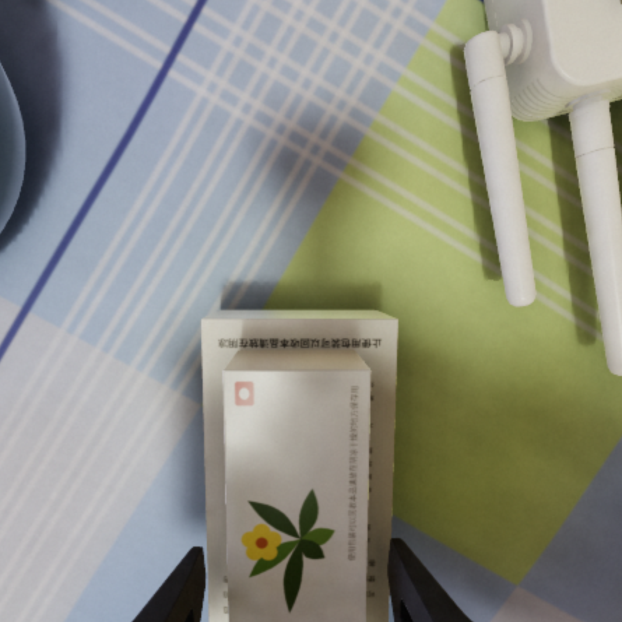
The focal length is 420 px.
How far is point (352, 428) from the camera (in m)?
0.103
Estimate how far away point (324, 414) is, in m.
0.103
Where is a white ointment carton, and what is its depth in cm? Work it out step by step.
Pixel: (285, 551)
Endpoints: (226, 505), (367, 505)
Span in the image = 367 - 226 = 141 px
True span: about 3.5 cm
Distance from the camera = focal length * true span / span in the image = 420 * 3.5 / 141 = 10.4 cm
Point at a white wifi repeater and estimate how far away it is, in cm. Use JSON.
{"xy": [573, 66], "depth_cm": 11.9}
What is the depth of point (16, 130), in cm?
13.2
